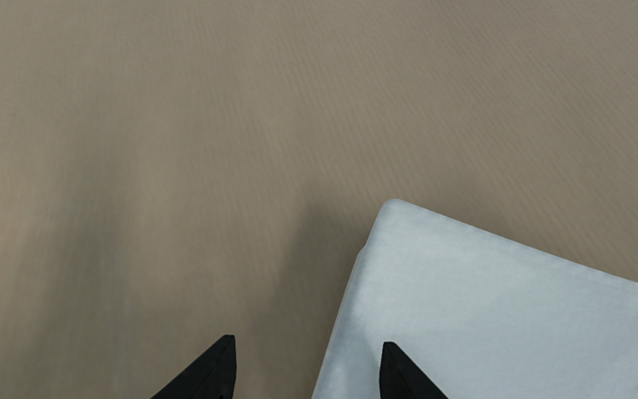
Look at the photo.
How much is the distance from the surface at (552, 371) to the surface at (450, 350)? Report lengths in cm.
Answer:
Roughly 2.8 cm.
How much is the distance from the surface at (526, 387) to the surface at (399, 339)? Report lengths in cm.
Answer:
Roughly 3.7 cm.
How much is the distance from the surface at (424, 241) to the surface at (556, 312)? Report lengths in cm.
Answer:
Roughly 4.4 cm.
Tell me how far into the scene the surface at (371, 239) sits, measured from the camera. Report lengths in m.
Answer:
0.130 m from the camera.
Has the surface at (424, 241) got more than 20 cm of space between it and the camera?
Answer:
No.
